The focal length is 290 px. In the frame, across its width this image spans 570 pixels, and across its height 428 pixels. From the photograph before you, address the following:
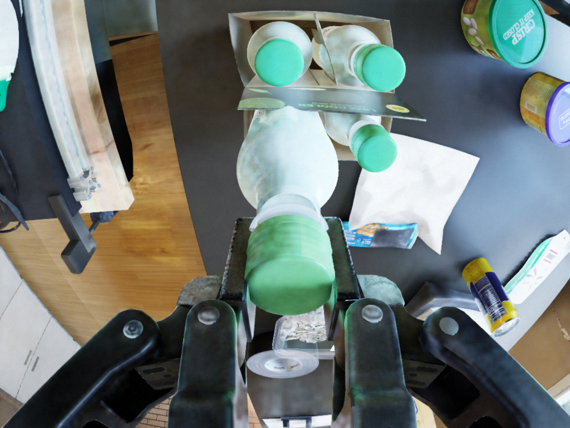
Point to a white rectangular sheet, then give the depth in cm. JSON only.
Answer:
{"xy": [391, 197], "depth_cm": 37.5}

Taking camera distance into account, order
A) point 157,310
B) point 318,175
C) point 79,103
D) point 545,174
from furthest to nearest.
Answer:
point 157,310 → point 545,174 → point 79,103 → point 318,175

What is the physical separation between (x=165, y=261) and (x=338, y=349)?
5.136 ft

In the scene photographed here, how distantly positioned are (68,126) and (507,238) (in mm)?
730

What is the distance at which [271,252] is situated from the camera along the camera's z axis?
0.072 m

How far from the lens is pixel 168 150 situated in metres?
1.106

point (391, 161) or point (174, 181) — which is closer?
point (391, 161)

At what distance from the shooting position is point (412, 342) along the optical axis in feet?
0.198

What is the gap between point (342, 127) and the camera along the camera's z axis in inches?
7.86

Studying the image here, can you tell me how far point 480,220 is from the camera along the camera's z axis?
405mm

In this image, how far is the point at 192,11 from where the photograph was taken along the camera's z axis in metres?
0.239

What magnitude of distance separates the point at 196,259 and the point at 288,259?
148.9 centimetres

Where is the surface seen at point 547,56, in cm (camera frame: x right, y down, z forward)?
(35.9, -21.5, 24.1)

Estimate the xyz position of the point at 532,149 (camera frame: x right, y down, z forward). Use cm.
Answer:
(37.8, -9.9, 32.5)

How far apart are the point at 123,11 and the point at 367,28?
0.415 m

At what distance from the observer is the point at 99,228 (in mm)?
1334

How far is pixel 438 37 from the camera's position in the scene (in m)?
0.252
